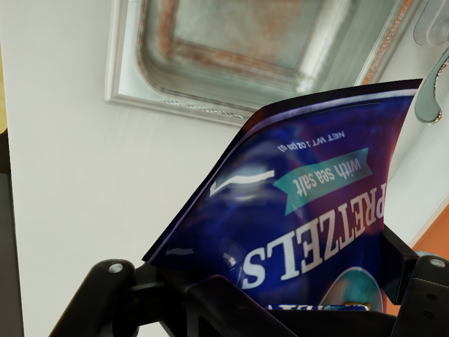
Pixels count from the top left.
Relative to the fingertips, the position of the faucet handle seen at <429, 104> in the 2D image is higher.
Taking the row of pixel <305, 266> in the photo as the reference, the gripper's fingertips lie above it.
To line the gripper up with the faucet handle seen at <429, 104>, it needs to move 22.6 centimetres to the right.
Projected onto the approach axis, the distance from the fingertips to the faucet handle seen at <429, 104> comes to 26.0 centimetres.
